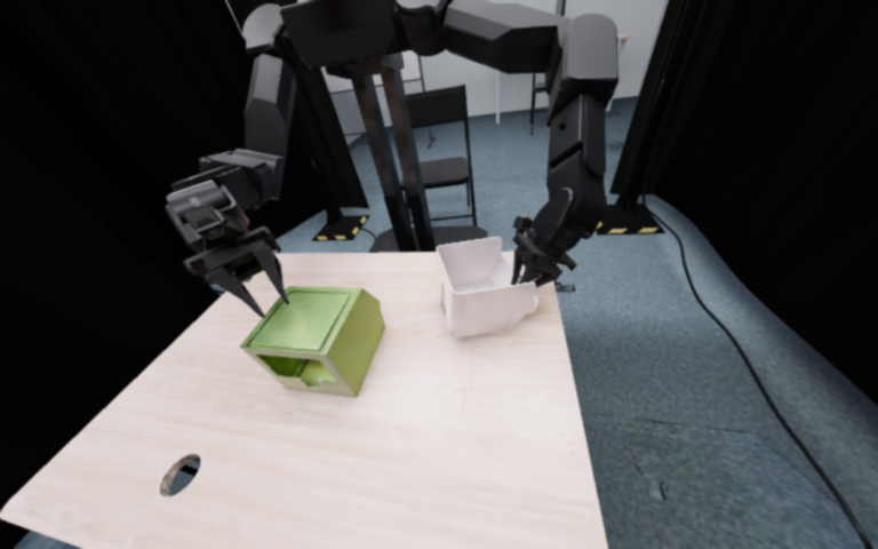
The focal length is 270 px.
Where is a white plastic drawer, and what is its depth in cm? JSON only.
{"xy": [471, 281], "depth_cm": 56.1}
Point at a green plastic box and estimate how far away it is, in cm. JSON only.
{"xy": [304, 334], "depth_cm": 37.5}
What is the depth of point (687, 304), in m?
1.174
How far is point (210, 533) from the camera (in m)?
0.326
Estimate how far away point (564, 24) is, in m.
0.496
